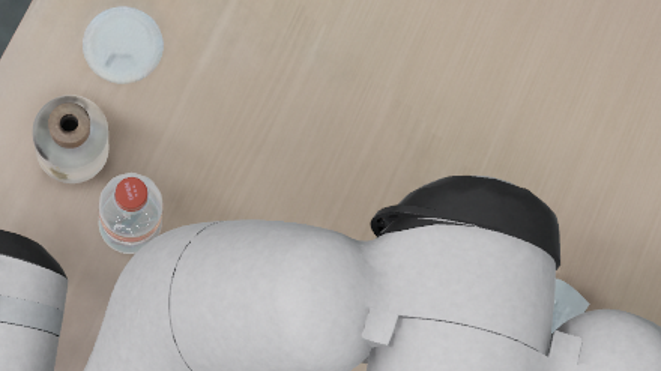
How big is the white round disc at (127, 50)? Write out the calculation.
True size: about 7.9 cm
Edges: (94, 17), (150, 73)
Size in the image = sqrt((150 - 94)^2 + (73 - 17)^2) = 79 px
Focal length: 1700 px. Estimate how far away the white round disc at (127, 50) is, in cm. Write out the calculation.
Depth = focal length * true size / size in the image = 1700 * 7.9 / 79 = 170.0 cm
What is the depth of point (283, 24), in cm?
169.9
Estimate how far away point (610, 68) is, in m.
1.724
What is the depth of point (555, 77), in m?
1.715
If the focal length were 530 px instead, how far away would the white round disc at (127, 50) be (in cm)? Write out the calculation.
Depth = focal length * true size / size in the image = 530 * 7.9 / 79 = 53.0 cm
